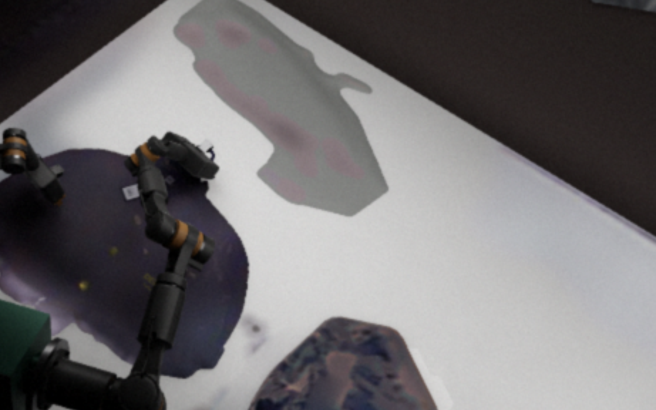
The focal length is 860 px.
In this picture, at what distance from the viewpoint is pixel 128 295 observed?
2.116 metres

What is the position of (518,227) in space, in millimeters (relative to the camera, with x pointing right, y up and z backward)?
(520, -60, -2360)

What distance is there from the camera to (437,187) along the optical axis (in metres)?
2.402

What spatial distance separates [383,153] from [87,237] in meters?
0.839

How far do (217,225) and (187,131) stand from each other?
32.3cm

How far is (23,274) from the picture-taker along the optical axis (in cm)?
211.7

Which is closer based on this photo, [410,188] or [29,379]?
[29,379]

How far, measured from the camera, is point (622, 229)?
2.393 meters

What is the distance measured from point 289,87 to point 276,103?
0.212 ft

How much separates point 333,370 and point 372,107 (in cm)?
84.7

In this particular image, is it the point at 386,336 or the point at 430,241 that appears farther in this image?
the point at 430,241

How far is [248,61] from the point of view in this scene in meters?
2.526

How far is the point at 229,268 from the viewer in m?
2.186

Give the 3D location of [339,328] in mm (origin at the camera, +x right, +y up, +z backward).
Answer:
(28, -299, -2100)

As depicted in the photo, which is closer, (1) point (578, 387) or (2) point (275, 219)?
(1) point (578, 387)

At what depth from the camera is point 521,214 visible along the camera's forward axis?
2.384 metres

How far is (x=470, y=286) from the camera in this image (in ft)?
7.365

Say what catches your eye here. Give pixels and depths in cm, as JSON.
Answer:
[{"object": "grey garment", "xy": [323, 172], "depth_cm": 237.4}]
